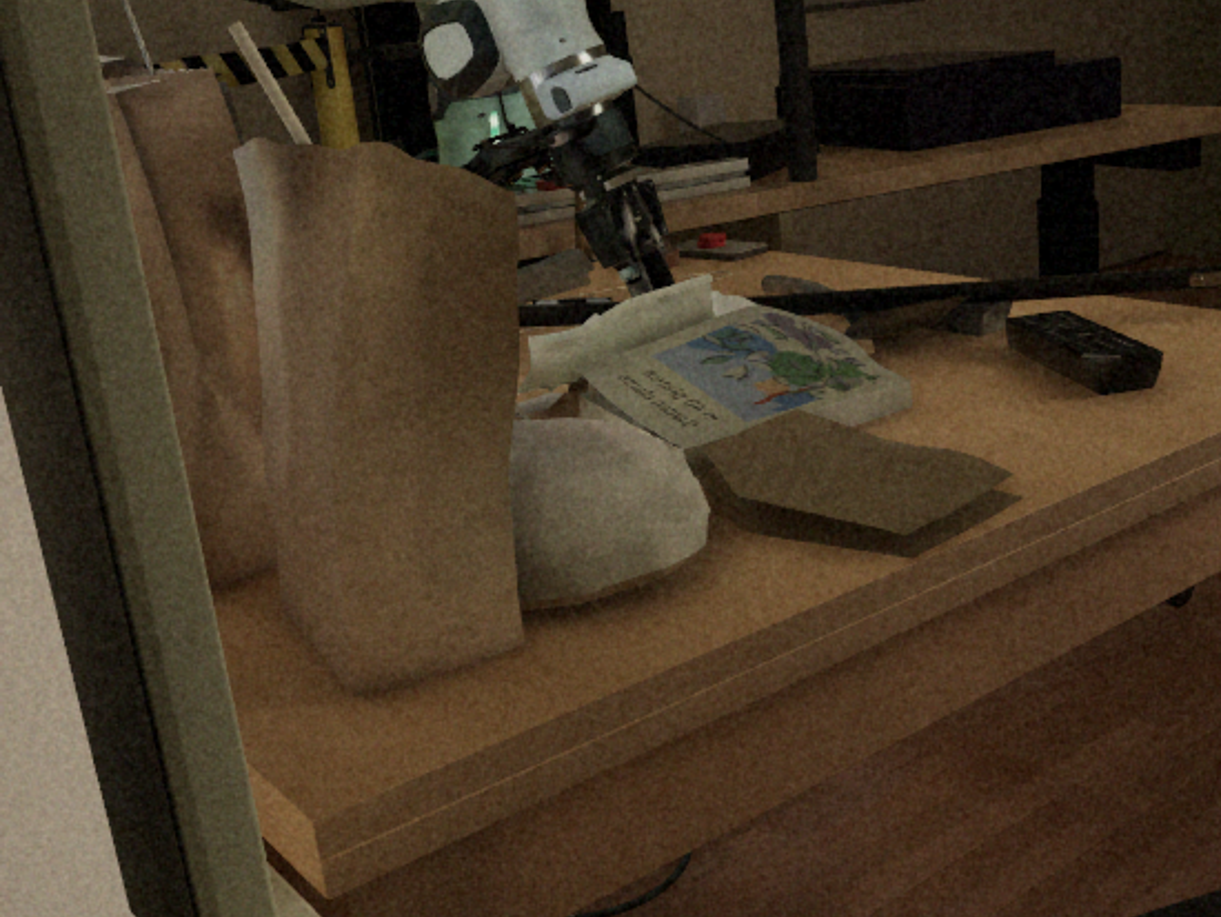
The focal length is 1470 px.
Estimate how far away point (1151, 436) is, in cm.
93.8
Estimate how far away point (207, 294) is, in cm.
81.1
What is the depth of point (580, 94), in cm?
125.3
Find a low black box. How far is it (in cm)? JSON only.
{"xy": [971, 101], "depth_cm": 210.4}
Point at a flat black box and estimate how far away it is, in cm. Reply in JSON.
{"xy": [875, 76], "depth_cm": 211.9}
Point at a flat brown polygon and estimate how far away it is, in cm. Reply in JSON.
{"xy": [864, 482], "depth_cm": 84.2}
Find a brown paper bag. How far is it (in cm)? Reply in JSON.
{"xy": [394, 465], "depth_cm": 68.0}
